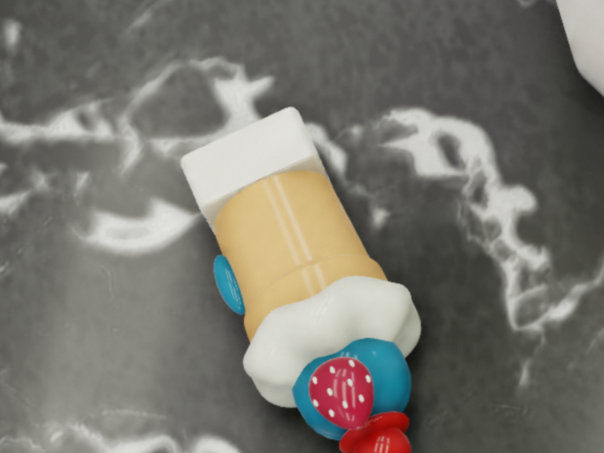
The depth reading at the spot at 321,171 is 44 cm.
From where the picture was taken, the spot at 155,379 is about 45 cm away.
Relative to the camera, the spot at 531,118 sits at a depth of 46 cm.
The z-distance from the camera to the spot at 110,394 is 45 cm.
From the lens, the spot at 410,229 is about 45 cm away.
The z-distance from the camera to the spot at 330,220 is 43 cm.
